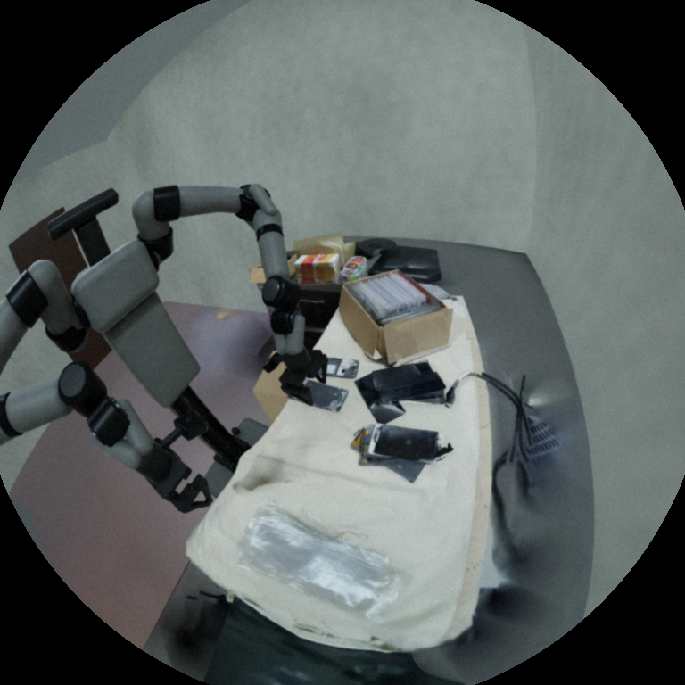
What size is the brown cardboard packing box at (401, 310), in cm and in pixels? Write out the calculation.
Physical size ≈ 28.6 cm
Opposite edges: (349, 329), (437, 299)
Size in pixels = √((437 - 349)² + (329 - 299)²) = 93 px
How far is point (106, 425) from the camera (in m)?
0.207
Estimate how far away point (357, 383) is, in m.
0.650
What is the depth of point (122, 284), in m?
0.373
